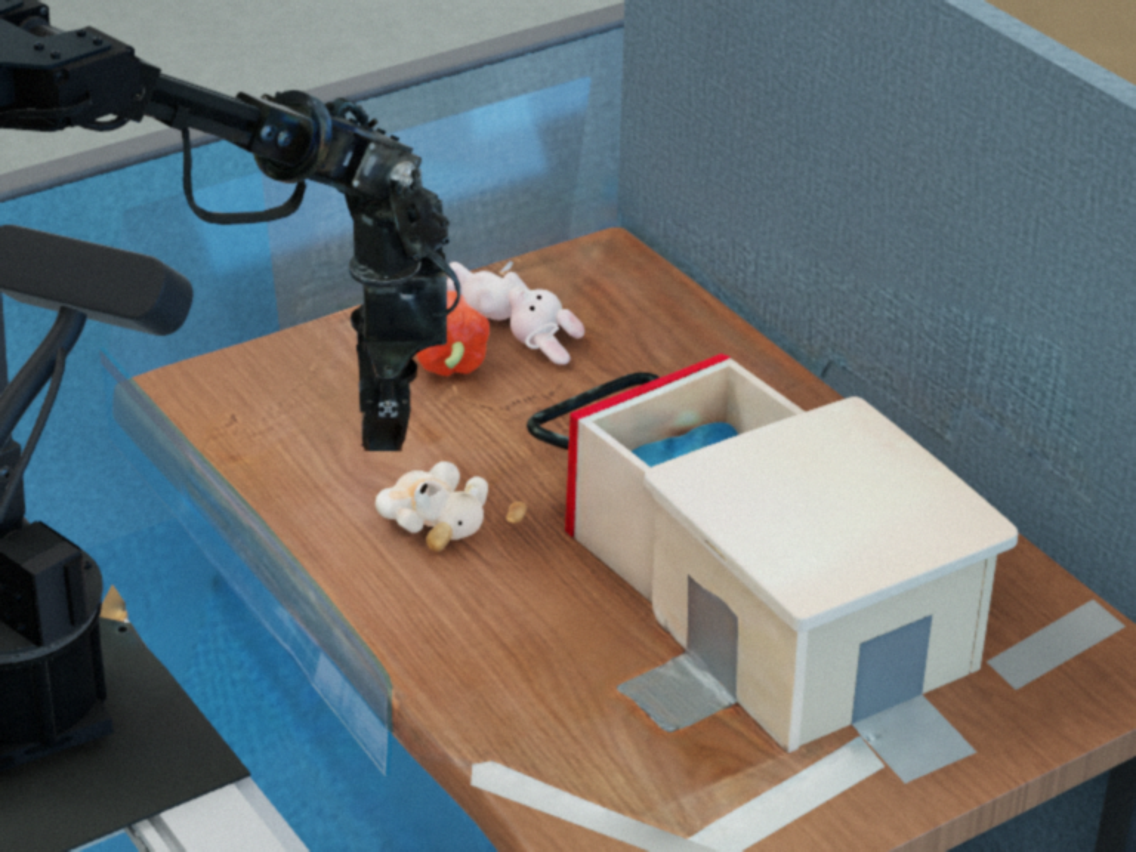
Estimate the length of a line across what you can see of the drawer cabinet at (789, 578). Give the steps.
Actual size ≈ 19.1 cm
Endpoints: (670, 631), (980, 496)
Size in the image = √((980 − 670)² + (631 − 496)²) = 338 px
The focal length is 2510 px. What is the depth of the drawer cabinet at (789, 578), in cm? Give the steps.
Distance from the camera = focal length × actual size ÷ size in the image = 2510 × 19.1 ÷ 338 = 141.8 cm
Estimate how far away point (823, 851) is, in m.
1.296
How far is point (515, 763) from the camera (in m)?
1.345
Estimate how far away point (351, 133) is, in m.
1.350
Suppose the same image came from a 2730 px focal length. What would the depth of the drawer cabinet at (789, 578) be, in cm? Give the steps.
Distance from the camera = focal length × actual size ÷ size in the image = 2730 × 19.1 ÷ 338 = 154.3 cm
